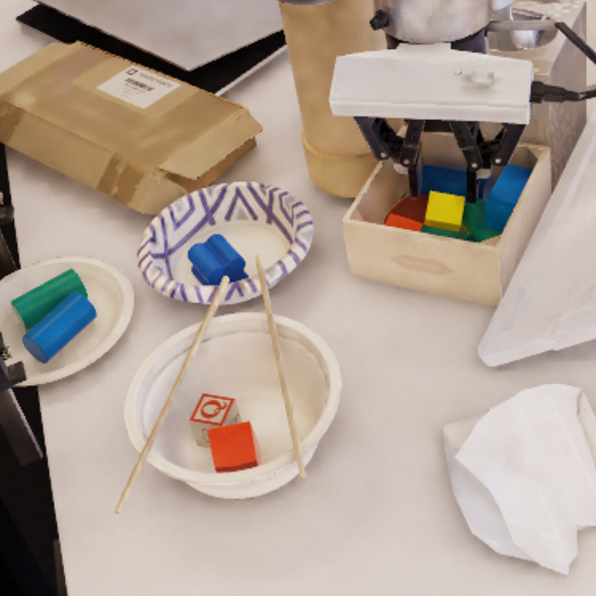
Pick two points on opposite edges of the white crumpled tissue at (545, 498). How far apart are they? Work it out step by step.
Physical size ~ 10.9 cm
Edge pixels: (499, 404), (574, 557)
Apparent size = sqrt((574 - 499)**2 + (557 - 404)**2) = 170 px
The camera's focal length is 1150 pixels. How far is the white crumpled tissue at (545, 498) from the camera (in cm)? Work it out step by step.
Depth = focal length * physical size / apparent size = 1150 * 10.9 / 170 = 73.7 cm
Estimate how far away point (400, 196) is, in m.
1.022
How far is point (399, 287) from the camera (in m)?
0.944
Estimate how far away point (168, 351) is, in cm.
85.6
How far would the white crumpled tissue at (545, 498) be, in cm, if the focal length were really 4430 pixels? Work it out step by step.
Depth = focal length * physical size / apparent size = 4430 * 10.9 / 170 = 284.0 cm
